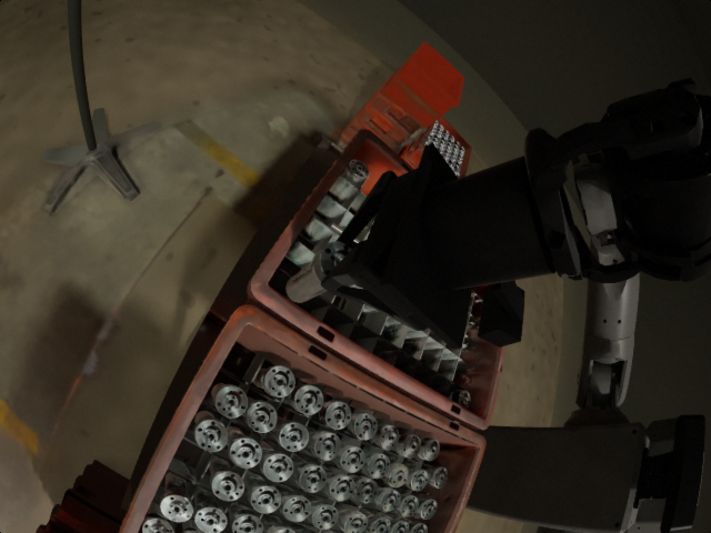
What's the z-distance of the grey stand seen at (93, 162) from the camera (cm)? Digits only.
Answer: 91.5
Is point (82, 478) nearer to the camera than point (420, 61), or the other way round?
Answer: point (82, 478)
Could you estimate how far point (269, 353) is from the camera (cm)? Digits only.
Answer: 35.2
From the camera, how far is point (513, 194) (cm)? Digits only.
Answer: 10.9
How far apart, point to point, are the grey stand seen at (93, 162) and point (332, 221) (cm)? Digits only.
Answer: 122.1
